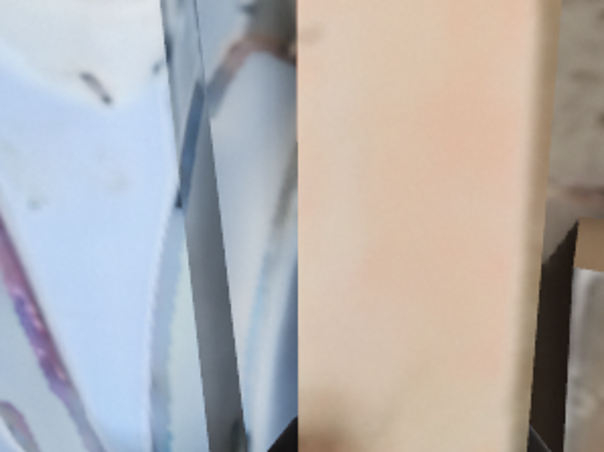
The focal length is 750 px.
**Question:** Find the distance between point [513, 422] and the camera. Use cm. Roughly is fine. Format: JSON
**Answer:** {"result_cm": 9}

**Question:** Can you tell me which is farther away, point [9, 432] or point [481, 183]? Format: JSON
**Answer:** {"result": "point [9, 432]"}

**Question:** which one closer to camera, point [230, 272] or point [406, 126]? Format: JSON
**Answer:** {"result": "point [406, 126]"}

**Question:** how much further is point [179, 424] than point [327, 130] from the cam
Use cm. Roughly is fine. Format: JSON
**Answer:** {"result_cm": 13}

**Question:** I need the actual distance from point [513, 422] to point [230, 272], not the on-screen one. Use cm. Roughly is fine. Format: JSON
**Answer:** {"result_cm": 12}

